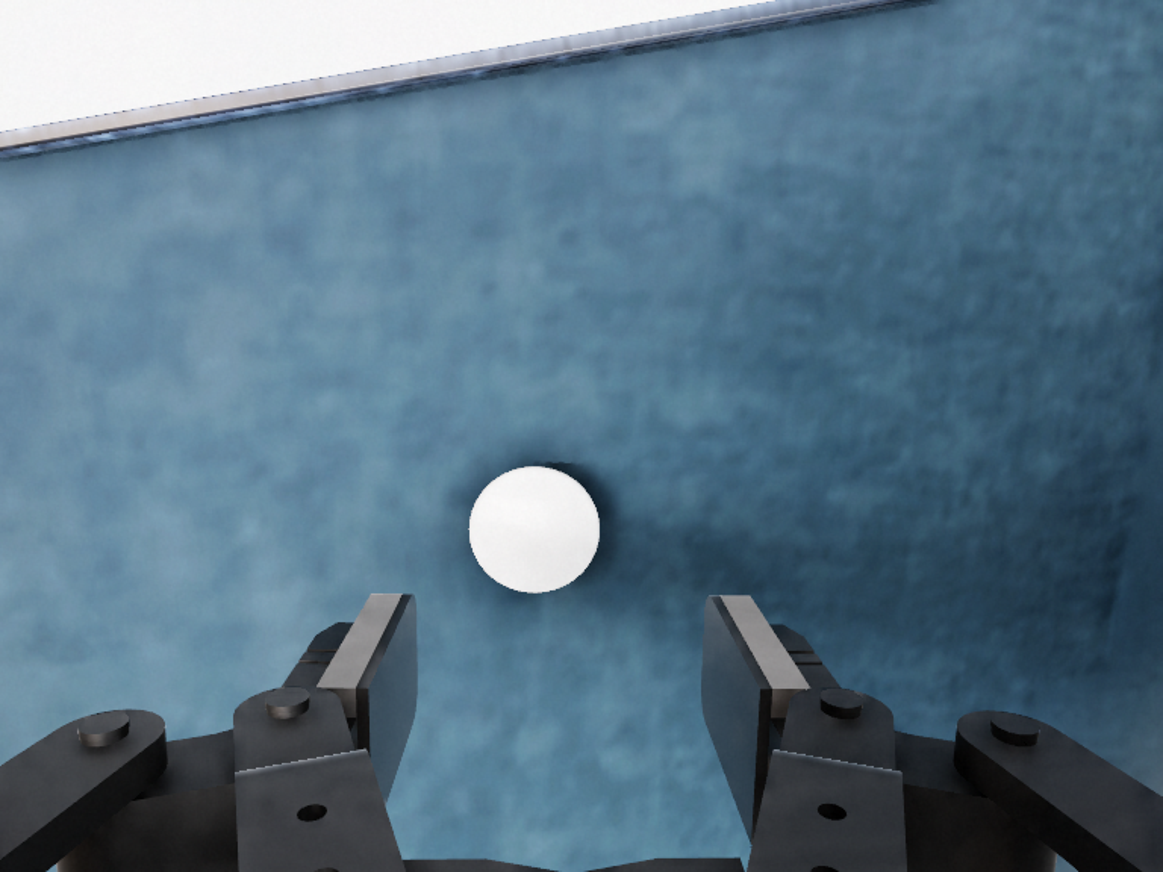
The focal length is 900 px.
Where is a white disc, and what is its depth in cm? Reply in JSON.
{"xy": [526, 544], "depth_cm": 19.4}
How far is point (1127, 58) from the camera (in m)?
0.192
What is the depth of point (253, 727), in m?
0.101
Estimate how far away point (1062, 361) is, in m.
0.203
